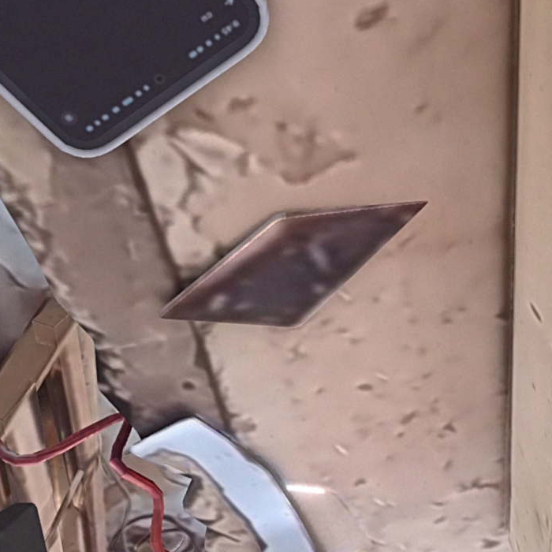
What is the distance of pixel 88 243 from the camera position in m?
0.32

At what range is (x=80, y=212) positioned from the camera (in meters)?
0.31

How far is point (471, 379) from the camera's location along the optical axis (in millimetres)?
404

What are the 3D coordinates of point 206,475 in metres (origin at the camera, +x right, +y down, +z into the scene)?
(-0.037, 0.106, 0.426)

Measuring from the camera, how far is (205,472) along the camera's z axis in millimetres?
425

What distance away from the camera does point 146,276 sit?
332 millimetres

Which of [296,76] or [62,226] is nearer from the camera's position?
[296,76]

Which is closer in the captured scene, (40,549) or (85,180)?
(40,549)

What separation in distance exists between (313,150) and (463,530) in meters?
0.31

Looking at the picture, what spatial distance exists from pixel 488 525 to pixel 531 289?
23.5cm

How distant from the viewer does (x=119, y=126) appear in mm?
272

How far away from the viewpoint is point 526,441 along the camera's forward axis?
40.5 cm

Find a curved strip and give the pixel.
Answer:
[290, 550]

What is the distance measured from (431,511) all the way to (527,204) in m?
0.24

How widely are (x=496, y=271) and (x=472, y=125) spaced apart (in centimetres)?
7.8

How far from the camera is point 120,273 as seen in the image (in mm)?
330

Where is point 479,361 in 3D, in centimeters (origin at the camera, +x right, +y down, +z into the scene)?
(10.1, 4.2, 39.4)

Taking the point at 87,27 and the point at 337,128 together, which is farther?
the point at 337,128
